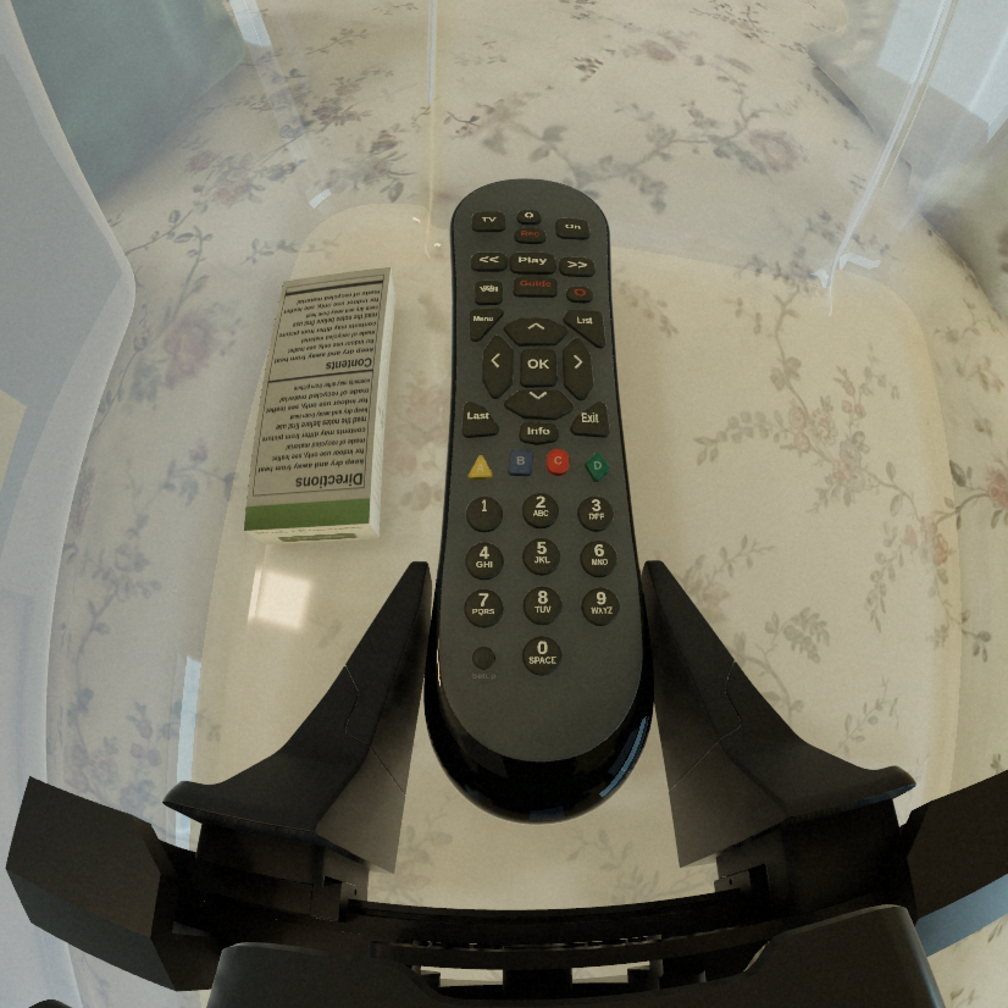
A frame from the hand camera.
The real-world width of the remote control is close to 44 mm.
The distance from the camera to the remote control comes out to 110 mm.
